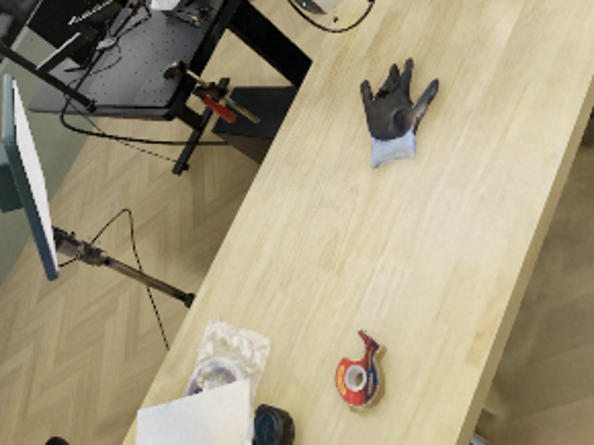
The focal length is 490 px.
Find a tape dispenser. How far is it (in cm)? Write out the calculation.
Position in the image: (373, 394)
Edge pixels: (348, 405), (380, 340)
Size in the image = √((380 - 348)² + (405 - 340)²) = 72 px
True size ≈ 8.6 cm
Depth = focal length · true size / size in the image = 490 · 8.6 / 72 = 58.5 cm
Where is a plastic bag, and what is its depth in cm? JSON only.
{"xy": [238, 359], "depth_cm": 75.1}
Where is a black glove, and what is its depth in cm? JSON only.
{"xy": [390, 134], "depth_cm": 74.2}
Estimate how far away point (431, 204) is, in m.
0.65
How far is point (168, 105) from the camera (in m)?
1.07
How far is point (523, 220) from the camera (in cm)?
55.8
